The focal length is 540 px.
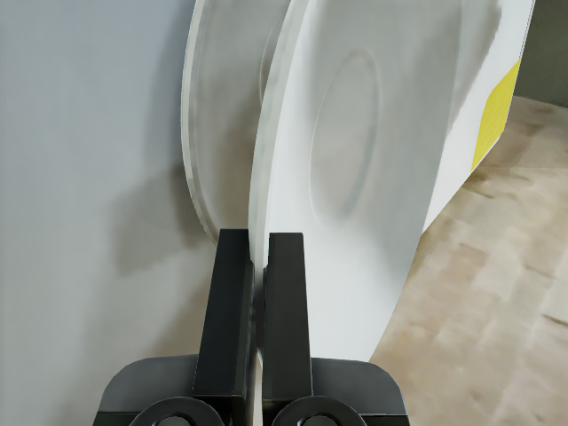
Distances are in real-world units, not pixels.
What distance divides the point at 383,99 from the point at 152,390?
13.0 centimetres

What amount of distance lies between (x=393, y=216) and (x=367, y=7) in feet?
0.273

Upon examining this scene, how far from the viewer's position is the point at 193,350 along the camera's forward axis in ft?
0.727

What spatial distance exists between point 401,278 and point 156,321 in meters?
0.091

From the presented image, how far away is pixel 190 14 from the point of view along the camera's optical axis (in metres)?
0.159

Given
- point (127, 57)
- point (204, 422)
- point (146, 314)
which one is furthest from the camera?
point (146, 314)

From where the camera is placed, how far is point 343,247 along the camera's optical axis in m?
0.172

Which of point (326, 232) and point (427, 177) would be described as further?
point (427, 177)

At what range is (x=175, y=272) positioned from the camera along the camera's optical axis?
0.637ft

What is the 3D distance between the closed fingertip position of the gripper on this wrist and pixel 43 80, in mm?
71

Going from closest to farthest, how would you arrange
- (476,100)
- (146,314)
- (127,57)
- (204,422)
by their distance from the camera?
(204,422)
(127,57)
(146,314)
(476,100)

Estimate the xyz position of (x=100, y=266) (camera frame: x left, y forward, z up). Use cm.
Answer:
(5.5, 16.3, -1.6)

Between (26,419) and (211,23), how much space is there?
12.5cm

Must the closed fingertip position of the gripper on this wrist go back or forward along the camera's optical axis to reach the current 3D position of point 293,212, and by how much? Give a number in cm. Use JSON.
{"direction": "forward", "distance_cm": 2.4}

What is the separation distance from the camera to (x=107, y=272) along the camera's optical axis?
16.6 centimetres

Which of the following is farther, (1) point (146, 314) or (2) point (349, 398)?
(1) point (146, 314)

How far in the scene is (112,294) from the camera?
17.1cm

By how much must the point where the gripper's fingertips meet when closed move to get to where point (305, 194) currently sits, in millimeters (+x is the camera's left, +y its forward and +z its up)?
(-10, 30, 16)

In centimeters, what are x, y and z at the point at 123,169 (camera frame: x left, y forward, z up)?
(4.7, 15.8, 1.3)

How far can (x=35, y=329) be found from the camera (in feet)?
0.495

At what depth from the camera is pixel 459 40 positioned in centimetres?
19.4

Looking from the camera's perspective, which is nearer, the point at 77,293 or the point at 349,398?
the point at 349,398

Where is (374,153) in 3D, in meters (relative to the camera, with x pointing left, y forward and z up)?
(-0.030, 0.180, 0.020)

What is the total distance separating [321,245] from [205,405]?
93 mm

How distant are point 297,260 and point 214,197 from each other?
8.3 cm

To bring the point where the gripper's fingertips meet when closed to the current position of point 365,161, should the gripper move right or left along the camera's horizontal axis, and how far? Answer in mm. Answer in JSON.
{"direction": "right", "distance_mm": 31}

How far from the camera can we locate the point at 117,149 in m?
0.153
